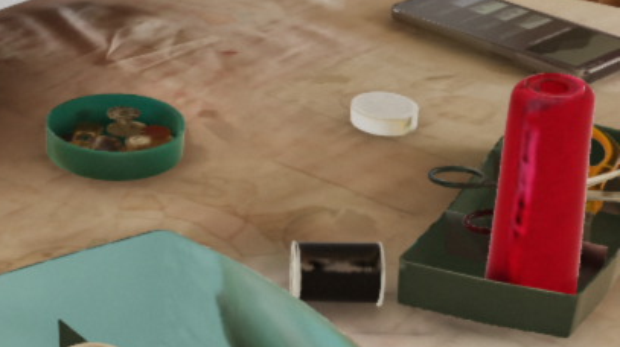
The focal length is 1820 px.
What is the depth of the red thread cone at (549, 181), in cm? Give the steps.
Actual span ≈ 4.2 cm
Endpoints: (499, 175), (586, 186)
Span in the image = √((586 - 499)² + (186 - 175)²) = 88 px
Distance = focal length · actual span / span in the image = 1820 · 4.2 / 88 = 86.9 cm
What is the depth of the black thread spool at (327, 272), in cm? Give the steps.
Actual span ≈ 5.1 cm
Endpoints: (289, 272), (385, 274)
Span in the image = √((385 - 289)² + (274 - 272)²) = 96 px
Distance = focal length · actual span / span in the image = 1820 · 5.1 / 96 = 96.7 cm
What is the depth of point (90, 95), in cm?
113.1
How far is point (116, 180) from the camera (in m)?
1.062
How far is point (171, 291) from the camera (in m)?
0.875
